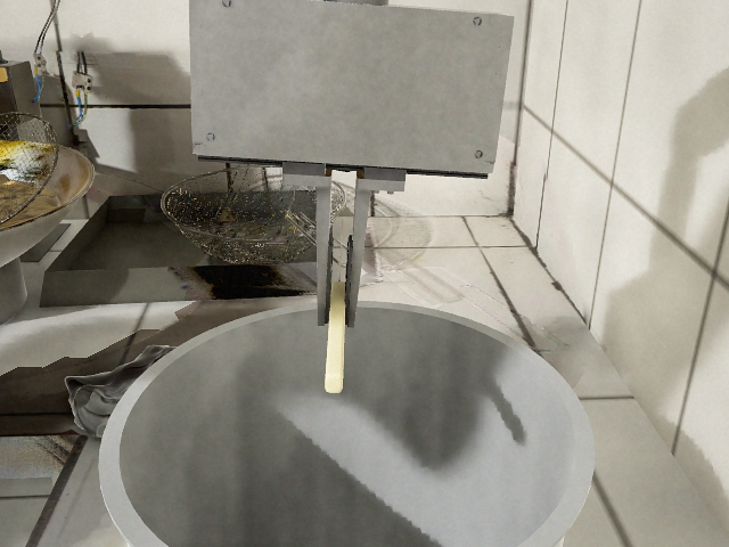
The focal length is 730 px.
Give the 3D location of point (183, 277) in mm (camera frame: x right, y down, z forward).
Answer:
(-309, 7, 1256)

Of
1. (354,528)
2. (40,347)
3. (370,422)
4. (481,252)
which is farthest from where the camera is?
(481,252)

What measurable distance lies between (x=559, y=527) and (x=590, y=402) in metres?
0.642

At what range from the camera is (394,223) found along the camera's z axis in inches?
63.73

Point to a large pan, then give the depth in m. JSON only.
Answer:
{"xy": [24, 235], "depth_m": 1.050}

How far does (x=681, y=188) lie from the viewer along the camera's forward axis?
0.871 m

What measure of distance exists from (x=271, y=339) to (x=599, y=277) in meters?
0.688

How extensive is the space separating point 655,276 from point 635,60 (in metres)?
0.301

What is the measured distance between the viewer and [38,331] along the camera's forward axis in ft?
3.868

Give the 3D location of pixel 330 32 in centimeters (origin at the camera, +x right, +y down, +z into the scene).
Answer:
(-1.7, -12.3, 37.3)

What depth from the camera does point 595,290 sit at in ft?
3.813

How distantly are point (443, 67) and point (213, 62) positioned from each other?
119mm

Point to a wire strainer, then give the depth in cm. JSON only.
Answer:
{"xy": [238, 168], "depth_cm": 151.1}

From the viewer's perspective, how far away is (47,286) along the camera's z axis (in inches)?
48.63

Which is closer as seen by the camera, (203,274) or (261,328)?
(261,328)

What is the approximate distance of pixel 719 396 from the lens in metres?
0.793

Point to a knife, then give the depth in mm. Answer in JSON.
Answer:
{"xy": [338, 317], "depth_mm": 423}

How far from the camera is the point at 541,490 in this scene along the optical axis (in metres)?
0.553

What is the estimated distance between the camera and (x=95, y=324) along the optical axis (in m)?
1.200

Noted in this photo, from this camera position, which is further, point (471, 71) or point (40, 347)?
point (40, 347)
